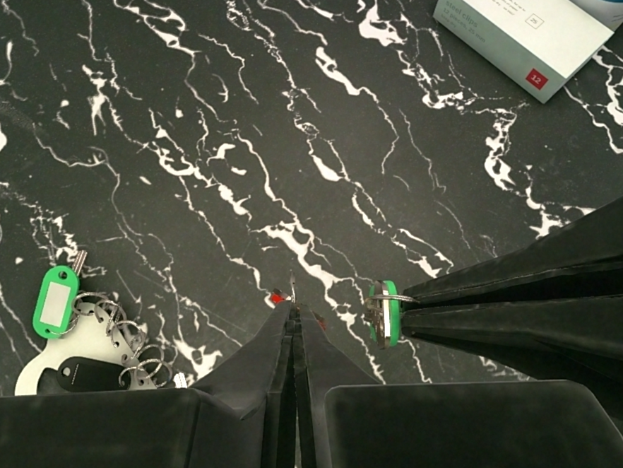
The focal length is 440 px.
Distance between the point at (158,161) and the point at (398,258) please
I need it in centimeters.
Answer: 19.0 cm
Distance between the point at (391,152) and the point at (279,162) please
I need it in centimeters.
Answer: 8.4 cm
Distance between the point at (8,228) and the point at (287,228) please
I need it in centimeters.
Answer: 20.0 cm
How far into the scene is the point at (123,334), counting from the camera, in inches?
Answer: 11.3 in
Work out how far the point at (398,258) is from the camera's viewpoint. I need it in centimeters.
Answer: 30.4 cm
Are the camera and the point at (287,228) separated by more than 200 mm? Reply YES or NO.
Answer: YES
